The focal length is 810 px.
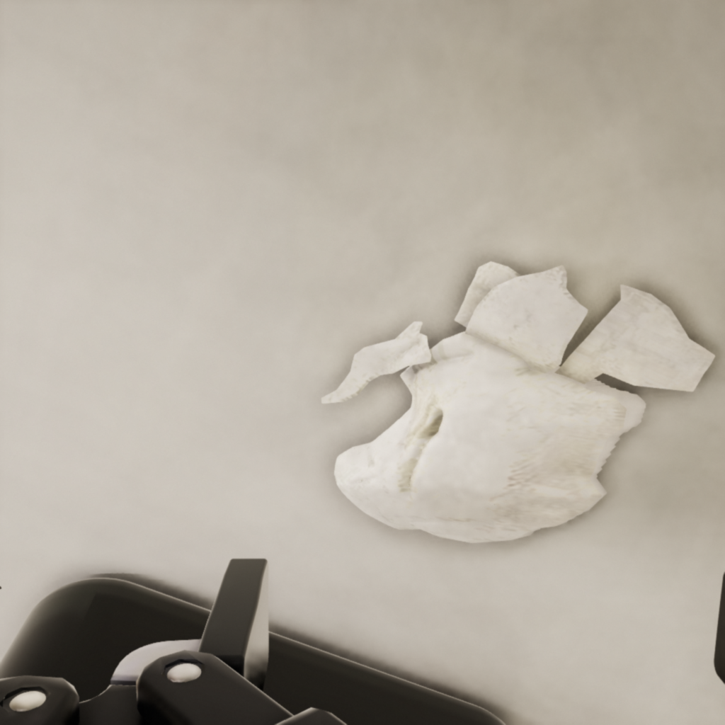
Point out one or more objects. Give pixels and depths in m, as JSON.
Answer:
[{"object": "white scraps", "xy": [520, 456], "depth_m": 0.213}]

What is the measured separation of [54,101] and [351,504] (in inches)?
5.28

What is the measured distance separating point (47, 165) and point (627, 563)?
0.200 m

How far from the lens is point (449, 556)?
9.78 inches

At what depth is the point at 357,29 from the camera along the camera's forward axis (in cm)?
18.8

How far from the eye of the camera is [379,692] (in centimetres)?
25.1

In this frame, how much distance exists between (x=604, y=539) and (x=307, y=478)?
92mm

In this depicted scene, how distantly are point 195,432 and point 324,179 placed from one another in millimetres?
81

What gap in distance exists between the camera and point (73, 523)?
242mm

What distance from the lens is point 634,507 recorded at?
0.792 ft

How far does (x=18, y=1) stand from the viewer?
7.27 inches

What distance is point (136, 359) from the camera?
221 mm

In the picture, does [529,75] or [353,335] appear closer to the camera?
[529,75]

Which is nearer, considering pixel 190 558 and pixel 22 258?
pixel 22 258

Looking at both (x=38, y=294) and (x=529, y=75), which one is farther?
(x=38, y=294)

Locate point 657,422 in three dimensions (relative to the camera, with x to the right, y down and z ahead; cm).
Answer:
(8.4, 1.7, 23.0)

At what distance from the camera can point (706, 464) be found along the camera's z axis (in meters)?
0.236

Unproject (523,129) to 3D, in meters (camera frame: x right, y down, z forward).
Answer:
(0.039, -0.057, 0.197)
